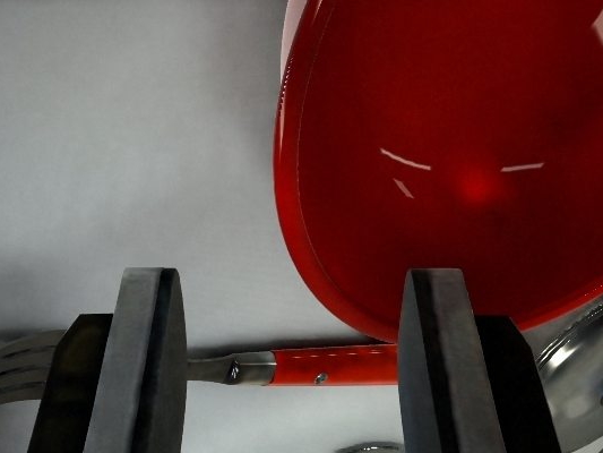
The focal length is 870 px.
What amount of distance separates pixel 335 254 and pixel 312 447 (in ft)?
0.50

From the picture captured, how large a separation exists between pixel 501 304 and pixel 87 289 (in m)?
0.11

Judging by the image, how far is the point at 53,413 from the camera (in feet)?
0.31

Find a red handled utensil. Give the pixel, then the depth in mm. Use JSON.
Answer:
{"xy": [295, 369], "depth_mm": 284}

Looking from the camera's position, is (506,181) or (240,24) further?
(506,181)

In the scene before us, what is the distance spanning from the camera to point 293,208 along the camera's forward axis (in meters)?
0.17

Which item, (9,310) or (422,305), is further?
(9,310)

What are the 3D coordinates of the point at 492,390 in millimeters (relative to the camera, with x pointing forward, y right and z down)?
(97, 21, 18)

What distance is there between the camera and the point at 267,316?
27.7 centimetres

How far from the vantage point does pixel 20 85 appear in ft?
0.63

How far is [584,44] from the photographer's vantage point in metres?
0.25

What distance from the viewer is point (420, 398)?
9.9 centimetres

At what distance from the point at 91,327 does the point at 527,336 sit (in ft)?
0.82

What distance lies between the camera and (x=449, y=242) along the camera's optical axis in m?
0.25

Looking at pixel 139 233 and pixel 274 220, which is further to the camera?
pixel 274 220

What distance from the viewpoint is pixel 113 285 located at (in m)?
0.24

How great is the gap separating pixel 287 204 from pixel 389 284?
0.201 feet

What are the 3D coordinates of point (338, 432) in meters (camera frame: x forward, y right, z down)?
(0.338, 0.014, 0.080)
